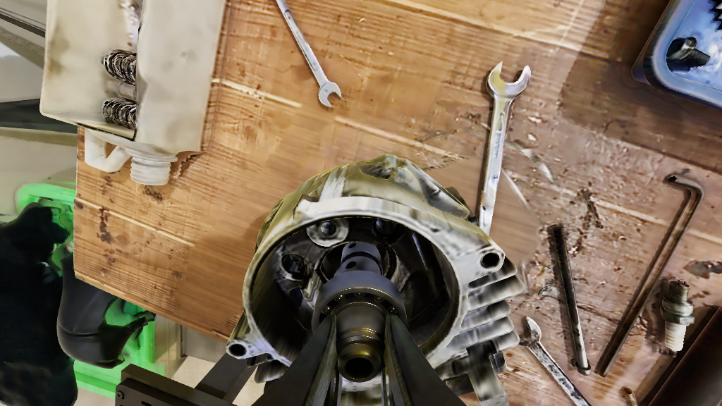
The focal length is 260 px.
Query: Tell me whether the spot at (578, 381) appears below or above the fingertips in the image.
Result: below
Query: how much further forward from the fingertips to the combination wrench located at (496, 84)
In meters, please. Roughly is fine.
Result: 0.14 m
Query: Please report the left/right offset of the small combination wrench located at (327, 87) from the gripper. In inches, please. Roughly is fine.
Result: 1 in to the left
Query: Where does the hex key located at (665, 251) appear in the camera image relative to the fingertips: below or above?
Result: above
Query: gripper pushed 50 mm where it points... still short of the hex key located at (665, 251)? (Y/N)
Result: Y
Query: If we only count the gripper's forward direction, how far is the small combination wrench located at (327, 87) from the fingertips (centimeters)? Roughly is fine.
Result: 17 cm
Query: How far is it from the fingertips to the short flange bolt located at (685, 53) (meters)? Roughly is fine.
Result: 0.26 m
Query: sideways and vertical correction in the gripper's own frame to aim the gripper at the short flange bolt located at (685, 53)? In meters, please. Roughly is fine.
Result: 0.21 m to the right, 0.11 m up
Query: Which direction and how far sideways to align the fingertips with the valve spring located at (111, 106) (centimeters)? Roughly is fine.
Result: 23 cm to the left
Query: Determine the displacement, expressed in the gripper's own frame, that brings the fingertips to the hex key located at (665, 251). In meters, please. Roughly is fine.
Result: 0.24 m to the right, 0.03 m down, 0.10 m forward
